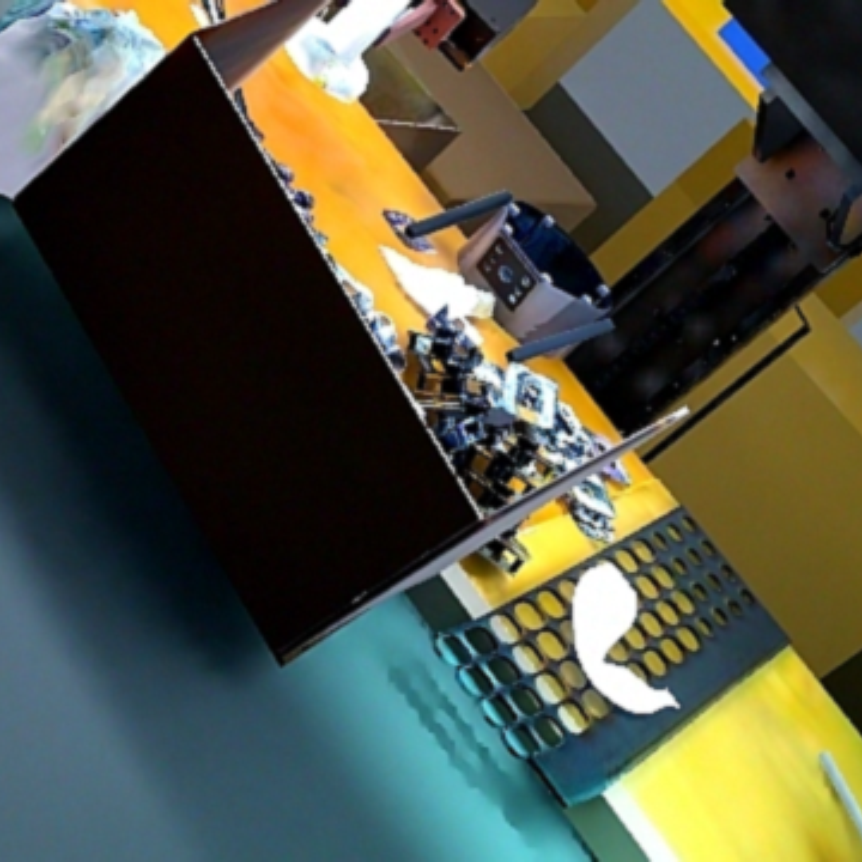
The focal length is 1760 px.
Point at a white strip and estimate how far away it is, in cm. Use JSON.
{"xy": [597, 595], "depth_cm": 117.0}
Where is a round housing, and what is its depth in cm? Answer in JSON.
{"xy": [561, 312], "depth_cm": 139.4}
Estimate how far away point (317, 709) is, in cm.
90.7
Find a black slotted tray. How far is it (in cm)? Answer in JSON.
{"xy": [709, 676], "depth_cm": 122.4}
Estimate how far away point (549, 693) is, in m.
1.043
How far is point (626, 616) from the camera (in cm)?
118.0
